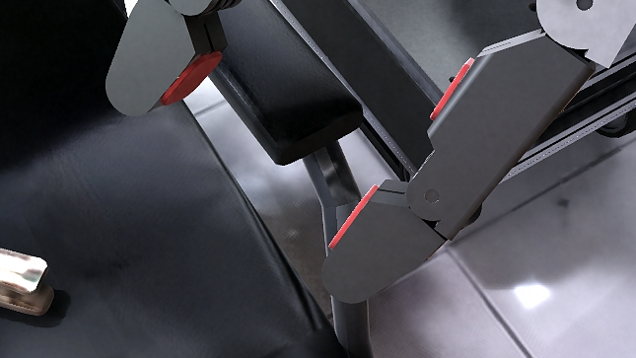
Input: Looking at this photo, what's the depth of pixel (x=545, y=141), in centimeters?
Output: 108.9 cm, roughly.
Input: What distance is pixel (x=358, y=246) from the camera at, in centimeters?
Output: Roughly 38.1 cm from the viewpoint.
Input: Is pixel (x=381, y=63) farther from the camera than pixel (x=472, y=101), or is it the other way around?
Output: That's pixel (x=381, y=63).
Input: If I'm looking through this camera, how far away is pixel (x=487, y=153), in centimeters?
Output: Roughly 35.5 cm.
